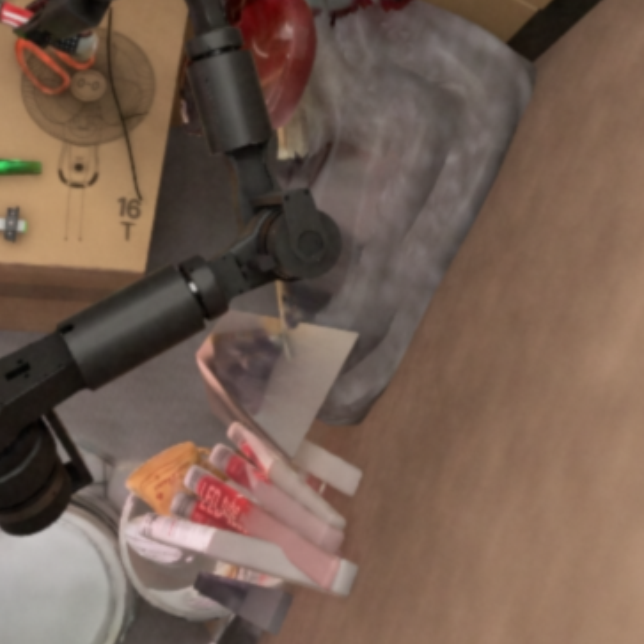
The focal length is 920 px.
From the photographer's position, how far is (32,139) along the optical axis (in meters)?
1.349

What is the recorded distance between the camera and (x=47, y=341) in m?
0.851

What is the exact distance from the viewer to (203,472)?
1714 mm

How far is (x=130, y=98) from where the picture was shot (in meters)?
1.392

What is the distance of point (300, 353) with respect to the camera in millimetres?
1566

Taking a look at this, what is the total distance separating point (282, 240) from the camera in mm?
842

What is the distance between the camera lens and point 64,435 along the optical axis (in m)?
0.886

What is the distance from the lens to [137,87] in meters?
1.396

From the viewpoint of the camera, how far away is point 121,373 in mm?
856
